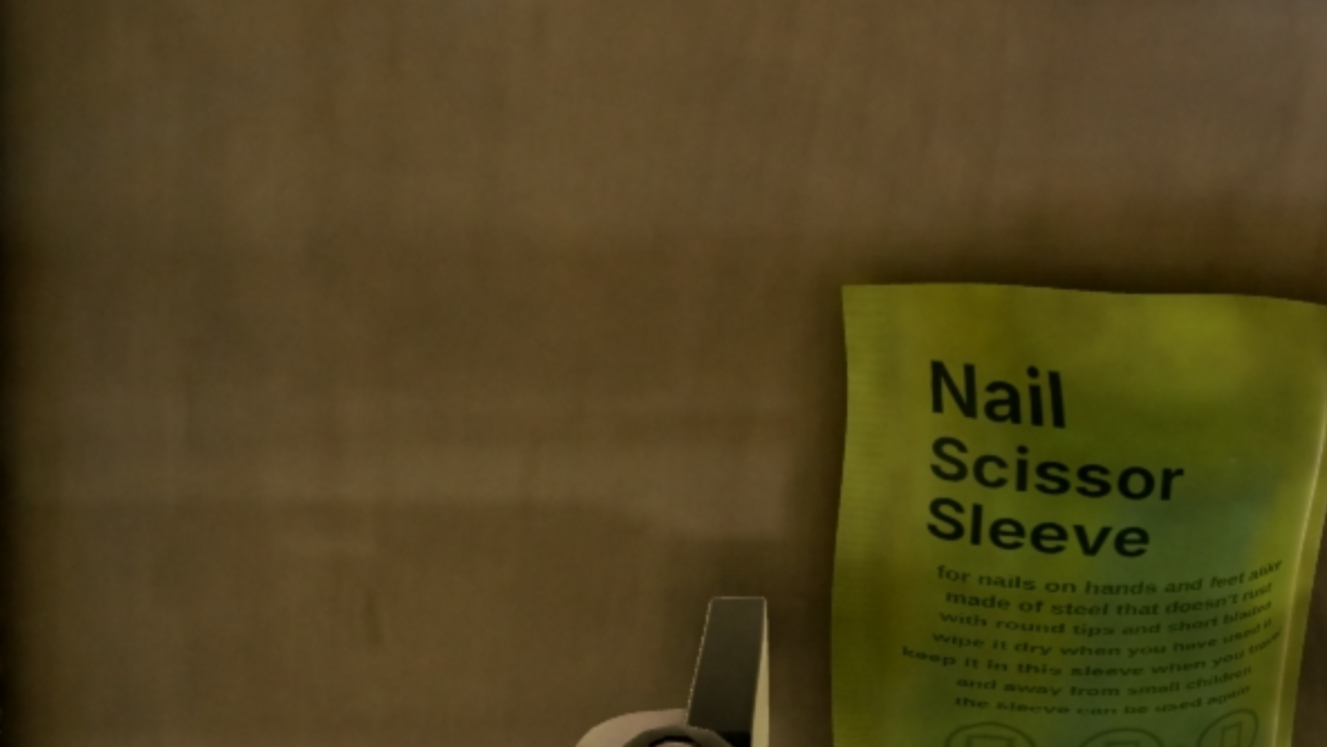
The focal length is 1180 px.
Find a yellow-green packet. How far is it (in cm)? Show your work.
Position in the image: (1117, 458)
Opposite edges: (831, 602), (1306, 622)
Apparent size = √((1306 − 831)² + (622 − 602)²) = 475 px
Actual size ≈ 6.3 cm
Depth = focal length × actual size ÷ apparent size = 1180 × 6.3 ÷ 475 = 15.7 cm
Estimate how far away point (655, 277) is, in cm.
15.5
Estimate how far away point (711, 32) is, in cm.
14.7
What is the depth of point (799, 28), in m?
0.15
